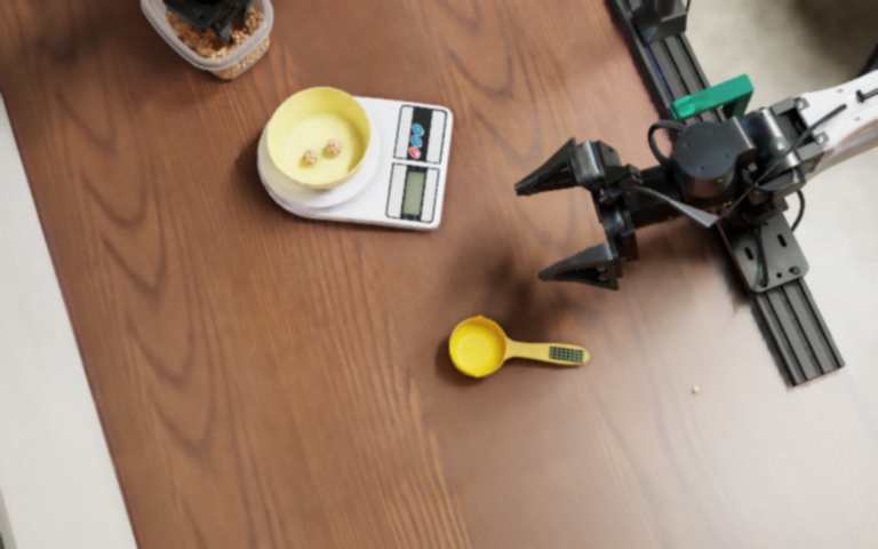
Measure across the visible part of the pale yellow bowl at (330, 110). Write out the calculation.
True span: about 11.5 cm
Edge pixels: (296, 181), (341, 91)
Span in pixels = sqrt((341 - 296)^2 + (181 - 91)^2) = 101 px
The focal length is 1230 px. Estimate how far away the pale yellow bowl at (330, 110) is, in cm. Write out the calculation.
Depth = focal length * true span / span in pixels = 1230 * 11.5 / 101 = 140.0 cm
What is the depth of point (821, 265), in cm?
215.3
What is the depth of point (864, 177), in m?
2.192
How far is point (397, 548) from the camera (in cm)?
134.4
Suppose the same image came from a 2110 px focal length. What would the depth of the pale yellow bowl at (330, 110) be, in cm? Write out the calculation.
Depth = focal length * true span / span in pixels = 2110 * 11.5 / 101 = 240.2 cm
